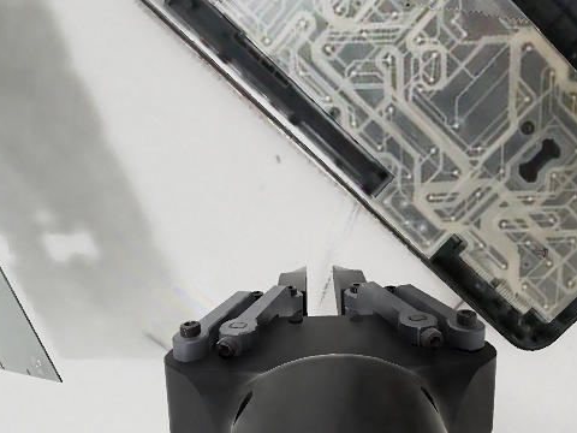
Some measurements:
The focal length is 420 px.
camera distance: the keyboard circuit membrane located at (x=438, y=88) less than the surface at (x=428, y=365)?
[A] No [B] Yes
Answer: [A]
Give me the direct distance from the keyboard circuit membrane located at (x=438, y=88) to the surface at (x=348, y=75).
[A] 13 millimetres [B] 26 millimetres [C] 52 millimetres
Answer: [C]
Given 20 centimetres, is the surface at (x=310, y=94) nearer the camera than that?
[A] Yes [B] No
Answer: [B]
